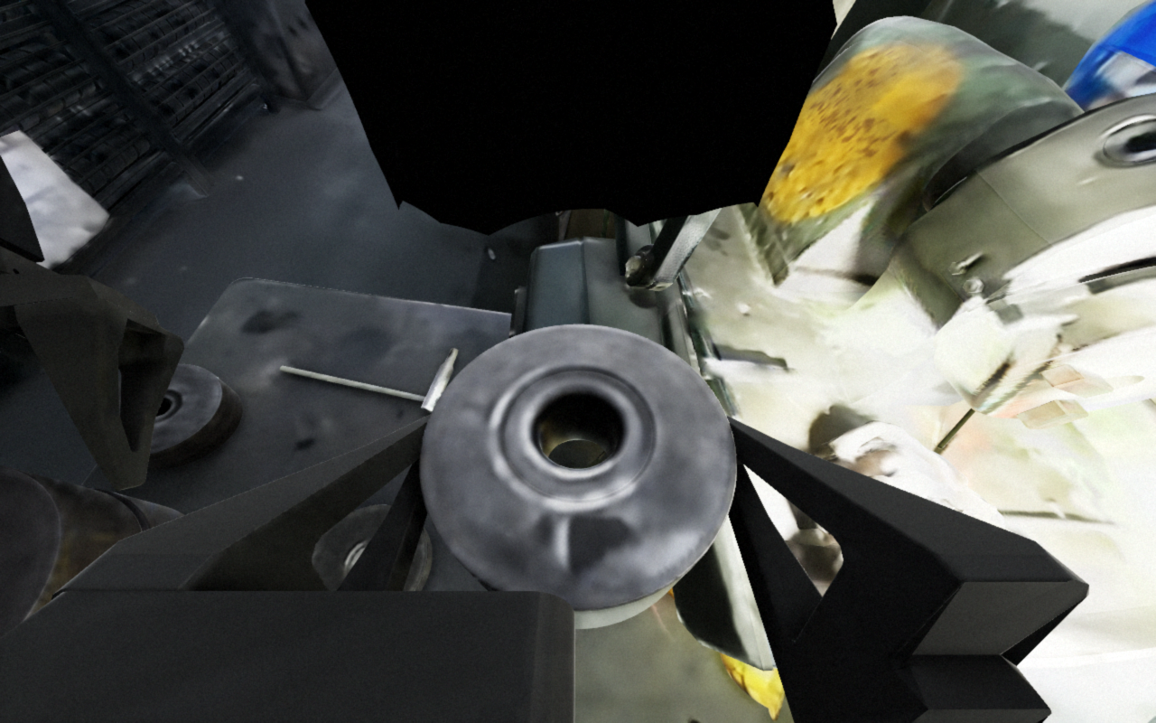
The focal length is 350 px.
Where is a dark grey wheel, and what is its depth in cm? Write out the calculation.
Pixel: (512, 401)
Edges: (471, 574), (684, 361)
Apparent size = √((684 − 471)² + (574 − 361)²) = 301 px
Real size ≈ 9.3 cm
Depth = focal length × real size / apparent size = 350 × 9.3 / 301 = 10.8 cm
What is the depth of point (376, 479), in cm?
8.6
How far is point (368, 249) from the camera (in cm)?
125.9
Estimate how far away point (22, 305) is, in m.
0.128
